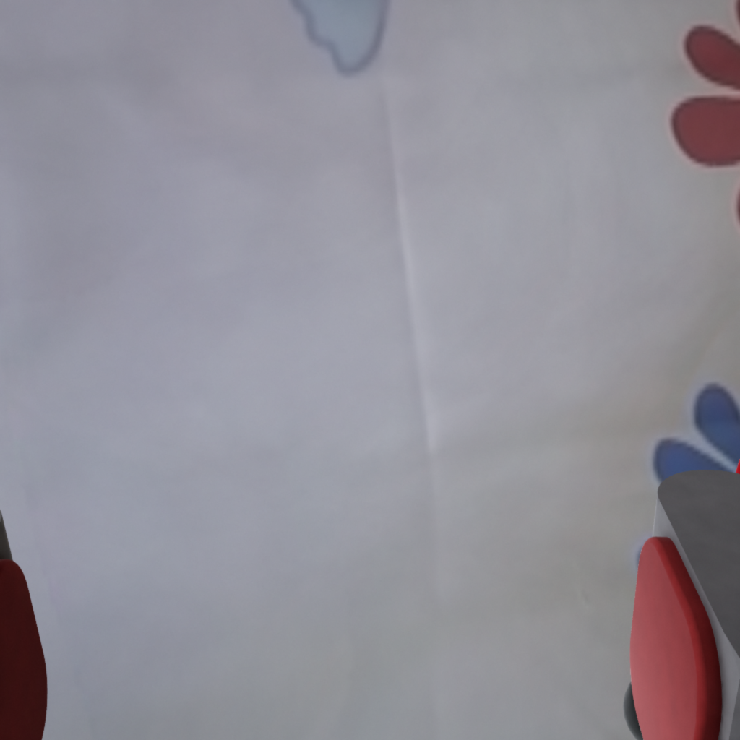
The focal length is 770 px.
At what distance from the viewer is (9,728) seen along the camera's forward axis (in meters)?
0.10

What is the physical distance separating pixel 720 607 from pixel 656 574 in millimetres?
15

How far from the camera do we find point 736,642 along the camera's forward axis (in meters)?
0.08

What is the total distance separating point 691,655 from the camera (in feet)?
0.29

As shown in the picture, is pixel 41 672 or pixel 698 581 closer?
pixel 698 581

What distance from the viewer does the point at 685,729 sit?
91 millimetres

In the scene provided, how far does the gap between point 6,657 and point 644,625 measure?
0.292 ft

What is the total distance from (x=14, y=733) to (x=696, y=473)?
10.5 cm

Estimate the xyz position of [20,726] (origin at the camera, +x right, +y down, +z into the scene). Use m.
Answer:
(-0.048, 0.049, 0.107)

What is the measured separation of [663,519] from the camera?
11.0 cm

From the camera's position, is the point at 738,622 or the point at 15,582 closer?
the point at 738,622

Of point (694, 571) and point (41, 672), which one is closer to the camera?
point (694, 571)

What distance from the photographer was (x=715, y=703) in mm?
86

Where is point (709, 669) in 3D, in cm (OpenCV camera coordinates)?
(3.8, 3.4, 8.7)

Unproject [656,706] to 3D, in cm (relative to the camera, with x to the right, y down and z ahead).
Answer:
(3.9, 4.6, 10.4)

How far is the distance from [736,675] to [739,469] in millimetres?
197

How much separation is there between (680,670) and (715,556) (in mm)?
15

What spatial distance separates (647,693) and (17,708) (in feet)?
0.29

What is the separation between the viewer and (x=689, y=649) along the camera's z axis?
0.295 feet

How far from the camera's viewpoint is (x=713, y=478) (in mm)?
118

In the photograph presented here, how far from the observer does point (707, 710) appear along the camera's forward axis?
0.09m
